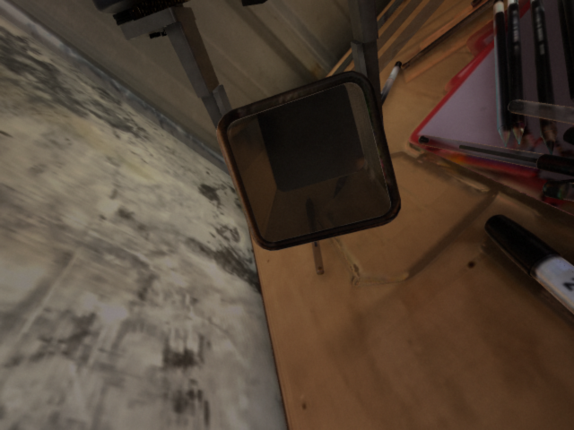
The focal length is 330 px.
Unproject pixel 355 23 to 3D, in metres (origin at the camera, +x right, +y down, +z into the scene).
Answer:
(0.035, -0.098, 0.167)

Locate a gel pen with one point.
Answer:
(500,155)

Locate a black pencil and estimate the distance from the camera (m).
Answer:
(544, 70), 0.198 m

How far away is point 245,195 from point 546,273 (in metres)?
0.143

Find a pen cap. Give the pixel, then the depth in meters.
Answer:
(566,190), 0.151 meters

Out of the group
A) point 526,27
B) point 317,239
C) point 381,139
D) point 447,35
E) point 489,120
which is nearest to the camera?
point 381,139

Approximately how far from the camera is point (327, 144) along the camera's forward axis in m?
0.242

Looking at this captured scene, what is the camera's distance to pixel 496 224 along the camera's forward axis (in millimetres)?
172

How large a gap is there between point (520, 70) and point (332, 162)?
13.6 cm

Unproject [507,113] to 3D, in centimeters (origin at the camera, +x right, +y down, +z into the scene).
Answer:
(13.7, -6.3, 20.2)

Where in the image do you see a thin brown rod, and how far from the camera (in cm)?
(409, 62), 33.7 cm

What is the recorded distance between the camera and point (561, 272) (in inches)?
5.48

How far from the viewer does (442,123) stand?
25.5cm

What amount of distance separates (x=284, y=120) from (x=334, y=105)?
3.8cm

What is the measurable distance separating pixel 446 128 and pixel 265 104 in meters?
0.165

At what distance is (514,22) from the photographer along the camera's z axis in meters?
0.240

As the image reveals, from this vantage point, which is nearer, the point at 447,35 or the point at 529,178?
the point at 529,178

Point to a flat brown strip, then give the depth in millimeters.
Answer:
(416, 3), 400 millimeters

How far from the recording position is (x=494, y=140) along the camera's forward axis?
20.9 centimetres

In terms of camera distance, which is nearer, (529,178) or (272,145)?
(529,178)

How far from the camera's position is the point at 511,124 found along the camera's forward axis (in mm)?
196

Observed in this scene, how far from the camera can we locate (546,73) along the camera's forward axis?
195 millimetres
